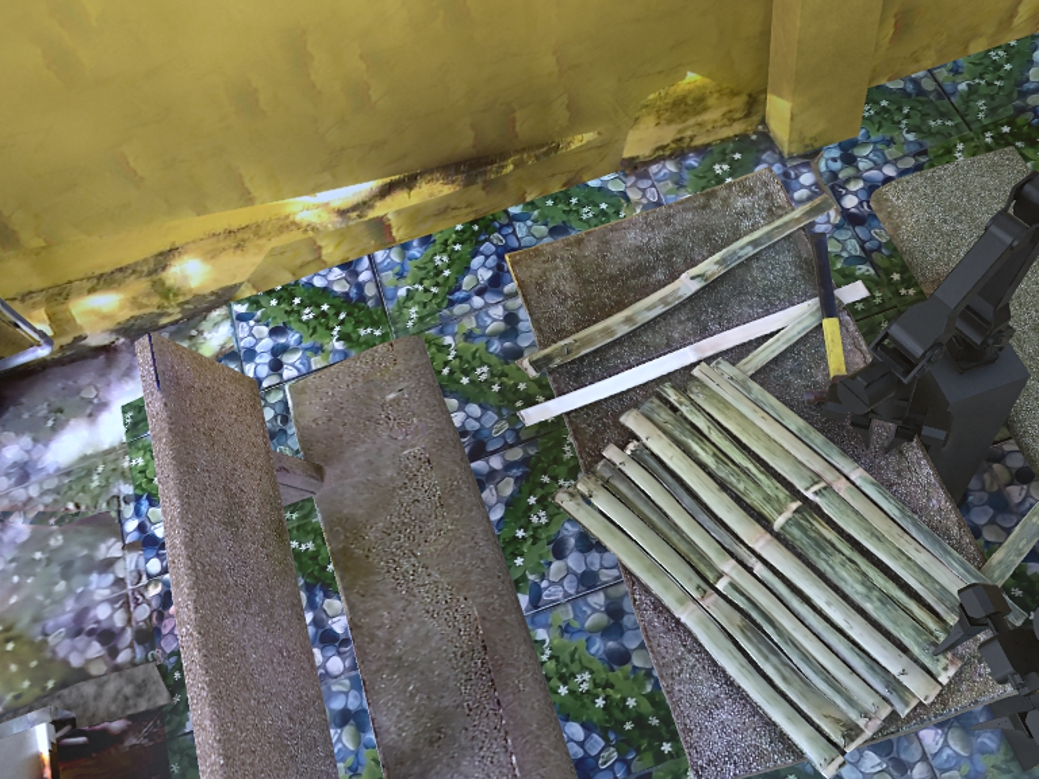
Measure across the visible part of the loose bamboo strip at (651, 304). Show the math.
Physical size ≈ 63.9 cm
Opposite edges: (526, 373), (834, 205)
Apparent size = √((834 - 526)² + (373 - 205)²) = 351 px
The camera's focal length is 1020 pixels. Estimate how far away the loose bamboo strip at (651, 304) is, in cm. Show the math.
Depth = focal length · physical size / apparent size = 1020 · 63.9 / 351 = 185.7 cm
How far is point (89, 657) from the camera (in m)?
2.382
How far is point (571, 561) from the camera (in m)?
2.271
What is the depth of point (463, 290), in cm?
265.3
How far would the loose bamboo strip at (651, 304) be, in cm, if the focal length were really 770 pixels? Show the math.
Depth = focal length · physical size / apparent size = 770 · 63.9 / 351 = 140.2 cm
